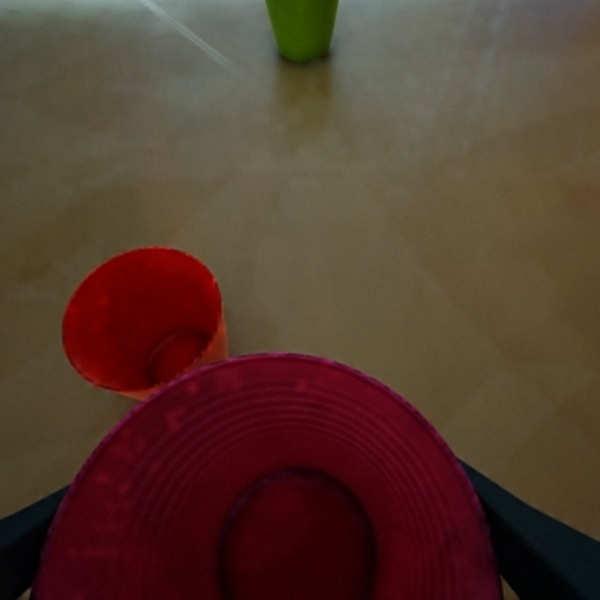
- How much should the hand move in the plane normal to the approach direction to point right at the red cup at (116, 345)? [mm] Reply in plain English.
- It's 108 millimeters left and 34 millimeters down.
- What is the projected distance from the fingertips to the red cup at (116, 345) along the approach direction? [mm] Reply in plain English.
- That'd be 148 millimeters.
